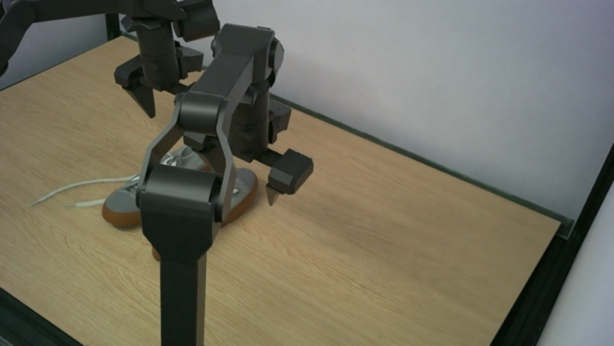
Which is the closer of the two, the spot at [27, 160] or the spot at [62, 288]?
Answer: the spot at [62, 288]
In this image, is the spot at [123, 71] over 60 cm away from the camera?
Answer: yes
What's the distance from my viewpoint to the spot at [447, 213]? Roughly is fine.
Answer: around 123 cm
